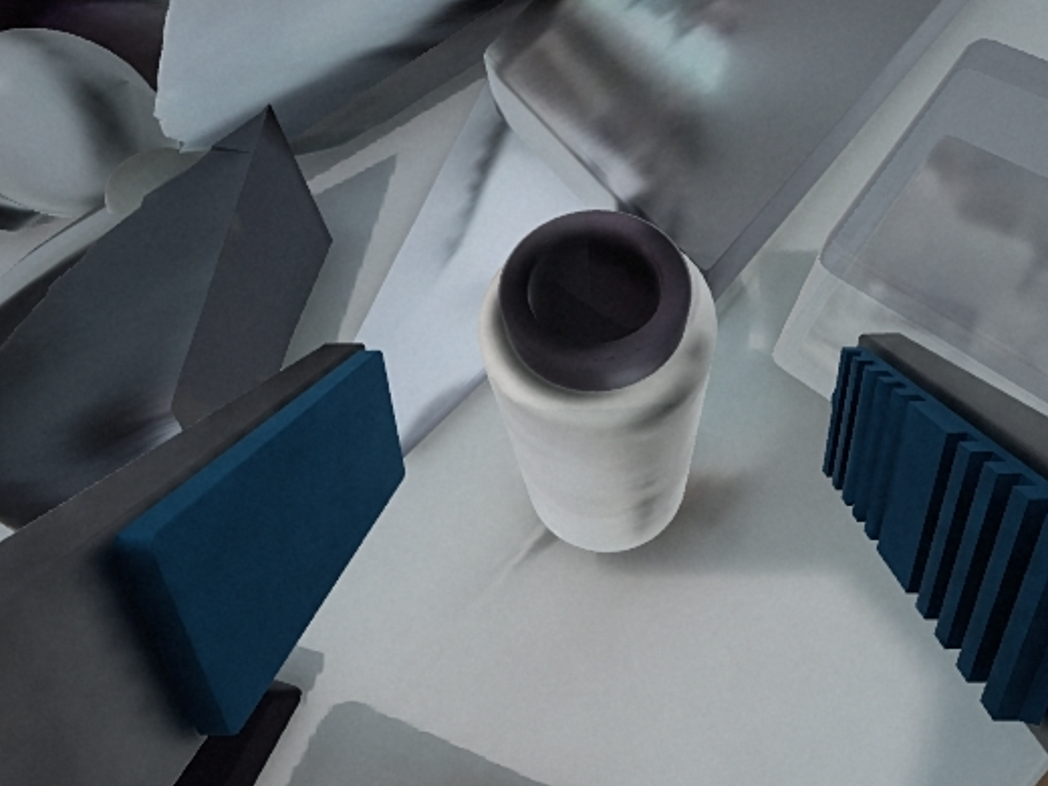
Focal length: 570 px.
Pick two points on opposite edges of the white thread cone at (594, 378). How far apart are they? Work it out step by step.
Actual size: about 4.1 cm
Endpoints: (481, 355), (703, 402)
Apparent size = sqrt((703 - 481)^2 + (402 - 355)^2) = 227 px
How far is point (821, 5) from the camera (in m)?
0.237
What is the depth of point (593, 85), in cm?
22.4
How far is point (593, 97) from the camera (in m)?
0.221
